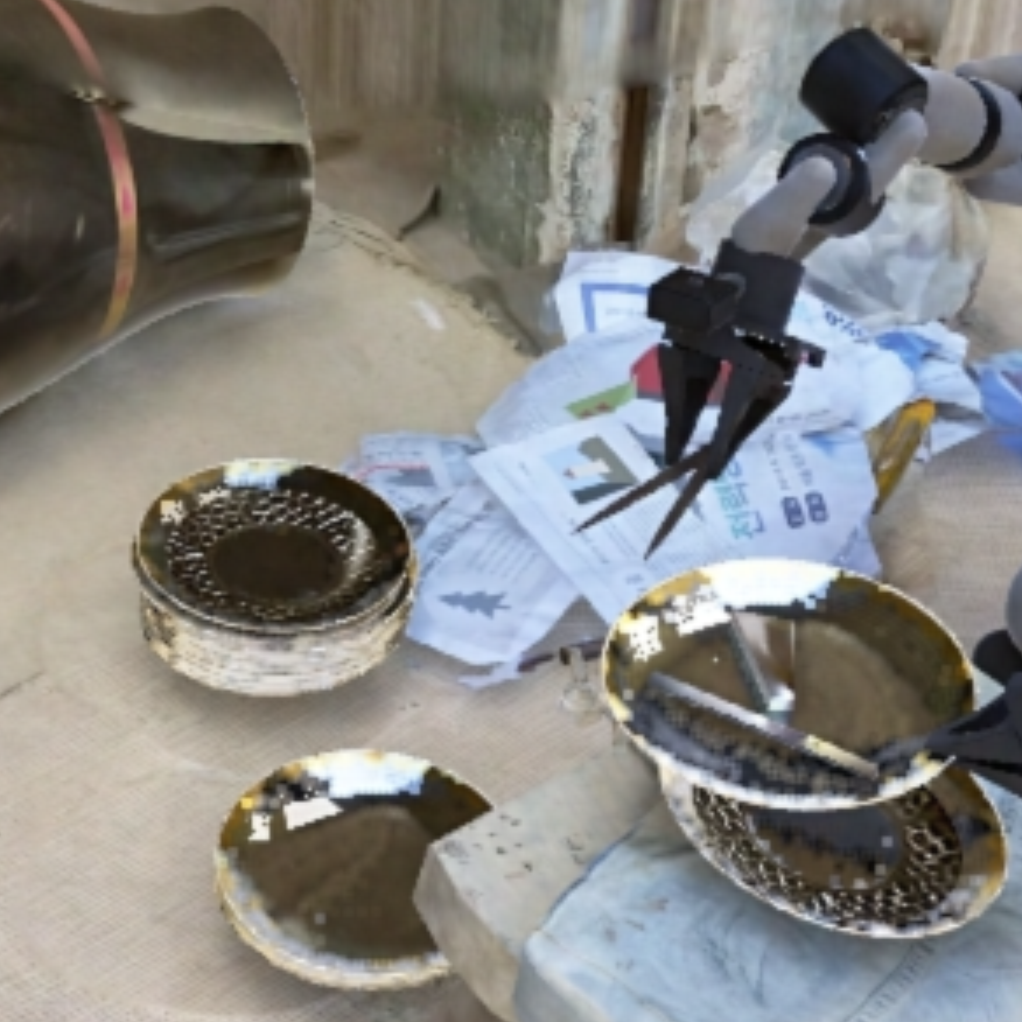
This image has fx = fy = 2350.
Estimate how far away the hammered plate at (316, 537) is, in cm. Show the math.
Real size ≈ 20.7 cm
Edges: (137, 546), (412, 546)
Size in the image = 412 - 137 = 275 px
Distance from the camera = focal length * real size / size in the image = 2350 * 20.7 / 275 = 176.9 cm
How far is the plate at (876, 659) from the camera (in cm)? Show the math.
Real size ≈ 20.8 cm
Edges: (602, 684), (976, 684)
Size in the image = 976 - 602 = 374 px
Distance from the camera = focal length * real size / size in the image = 2350 * 20.8 / 374 = 130.7 cm
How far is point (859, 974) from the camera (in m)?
1.26
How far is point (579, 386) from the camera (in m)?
2.12
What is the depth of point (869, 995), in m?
1.25
